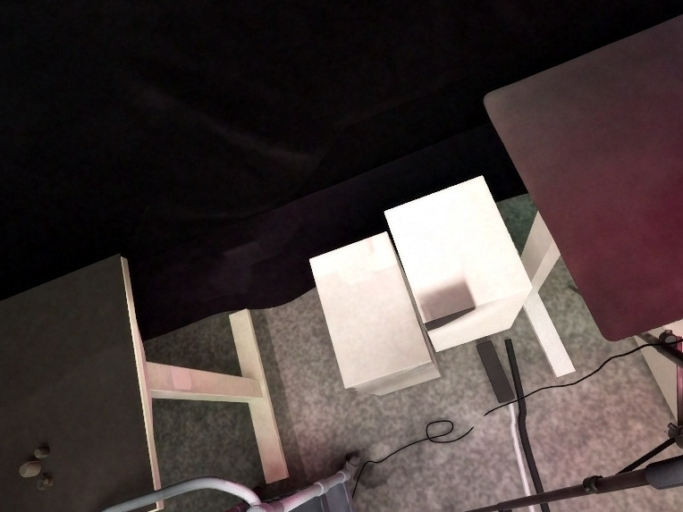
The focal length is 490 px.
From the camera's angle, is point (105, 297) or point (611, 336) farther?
point (105, 297)

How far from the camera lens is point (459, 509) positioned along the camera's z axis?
158.6 centimetres

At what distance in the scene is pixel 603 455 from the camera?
60.58 inches

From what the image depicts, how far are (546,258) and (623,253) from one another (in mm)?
326

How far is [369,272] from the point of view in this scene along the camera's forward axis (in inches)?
51.42

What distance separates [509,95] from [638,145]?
289 millimetres

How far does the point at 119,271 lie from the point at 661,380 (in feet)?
5.19

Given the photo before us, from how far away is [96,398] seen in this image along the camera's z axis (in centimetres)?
110.0

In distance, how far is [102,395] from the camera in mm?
1099

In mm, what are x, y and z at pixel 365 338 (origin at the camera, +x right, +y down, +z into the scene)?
(61, 212, 1255)

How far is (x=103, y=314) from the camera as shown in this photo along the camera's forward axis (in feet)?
3.81

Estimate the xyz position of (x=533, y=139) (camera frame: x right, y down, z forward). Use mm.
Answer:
(418, -253, 1062)

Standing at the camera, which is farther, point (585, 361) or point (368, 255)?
point (585, 361)

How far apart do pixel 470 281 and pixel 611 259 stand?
1.071 ft

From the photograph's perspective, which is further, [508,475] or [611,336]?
[508,475]

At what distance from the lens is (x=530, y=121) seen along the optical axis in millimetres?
1076

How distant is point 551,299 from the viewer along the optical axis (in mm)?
1715
